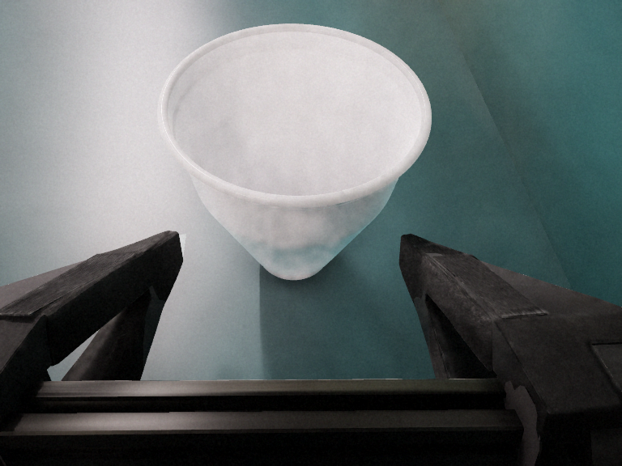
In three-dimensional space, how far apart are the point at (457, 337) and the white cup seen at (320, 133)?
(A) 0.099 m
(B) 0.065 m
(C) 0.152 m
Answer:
A
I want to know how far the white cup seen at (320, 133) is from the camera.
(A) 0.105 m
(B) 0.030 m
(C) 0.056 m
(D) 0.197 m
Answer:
D
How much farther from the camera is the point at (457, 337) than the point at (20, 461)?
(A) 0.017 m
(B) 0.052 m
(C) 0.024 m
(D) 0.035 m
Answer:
B
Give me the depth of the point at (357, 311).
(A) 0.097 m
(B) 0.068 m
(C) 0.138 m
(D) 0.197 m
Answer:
D
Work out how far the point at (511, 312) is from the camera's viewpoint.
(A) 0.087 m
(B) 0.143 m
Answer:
A
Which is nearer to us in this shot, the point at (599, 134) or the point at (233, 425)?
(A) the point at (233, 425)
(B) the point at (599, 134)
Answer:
A
